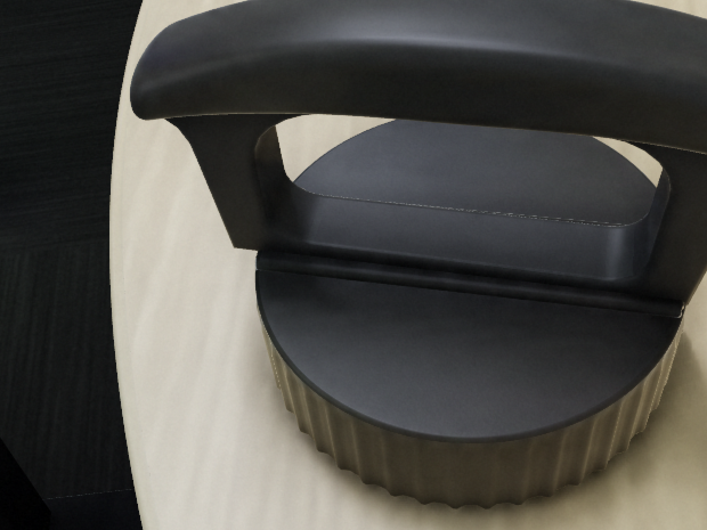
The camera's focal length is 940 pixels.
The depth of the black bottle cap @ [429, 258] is 145 millimetres.
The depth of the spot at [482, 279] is 144 millimetres.
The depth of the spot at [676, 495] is 143 millimetres.
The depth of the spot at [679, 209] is 125 millimetres.
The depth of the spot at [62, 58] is 1355 millimetres.
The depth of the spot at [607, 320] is 139 millimetres.
